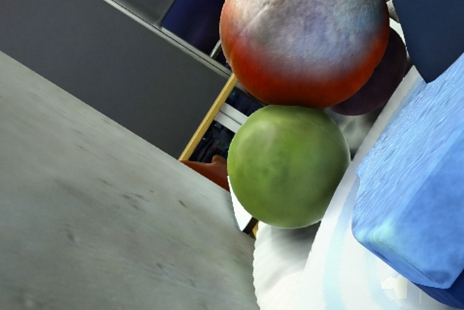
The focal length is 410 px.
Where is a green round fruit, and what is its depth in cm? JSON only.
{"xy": [290, 147], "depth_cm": 18.3}
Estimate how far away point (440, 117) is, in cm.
9.0
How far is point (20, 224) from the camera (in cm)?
12.9
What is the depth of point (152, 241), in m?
0.183
